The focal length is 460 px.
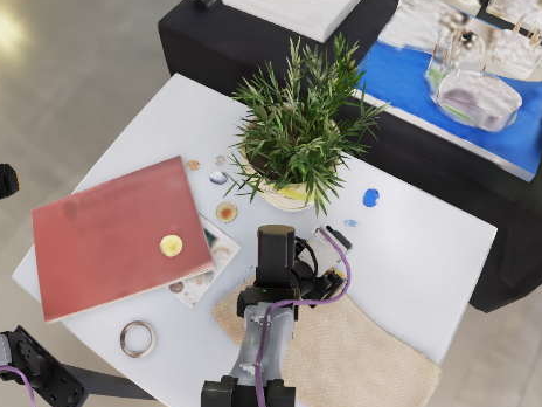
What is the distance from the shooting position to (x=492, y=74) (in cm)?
102.9

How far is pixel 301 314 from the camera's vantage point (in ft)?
2.67

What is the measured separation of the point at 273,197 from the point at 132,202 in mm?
316

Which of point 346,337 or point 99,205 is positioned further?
point 99,205

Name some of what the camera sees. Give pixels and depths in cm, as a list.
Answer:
- green plant [276,151]: 75.7 cm
- large red book [78,267]: 88.9 cm

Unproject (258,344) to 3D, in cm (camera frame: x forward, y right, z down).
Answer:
(50.8, -1.6, 15.8)

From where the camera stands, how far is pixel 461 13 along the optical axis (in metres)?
1.13

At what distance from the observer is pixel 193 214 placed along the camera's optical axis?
3.007ft

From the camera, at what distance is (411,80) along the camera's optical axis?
3.400 ft

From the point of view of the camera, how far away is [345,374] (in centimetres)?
77.4

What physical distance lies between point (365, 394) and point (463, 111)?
63.9cm

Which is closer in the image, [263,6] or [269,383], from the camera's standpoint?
[269,383]

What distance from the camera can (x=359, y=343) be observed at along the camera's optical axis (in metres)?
0.80

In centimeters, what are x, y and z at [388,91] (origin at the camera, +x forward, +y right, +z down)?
(102.5, 26.9, -25.9)

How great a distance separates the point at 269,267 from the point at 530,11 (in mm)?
1125

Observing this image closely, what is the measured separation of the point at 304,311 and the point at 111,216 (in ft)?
1.44

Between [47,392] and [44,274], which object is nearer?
[47,392]

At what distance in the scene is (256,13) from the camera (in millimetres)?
1196
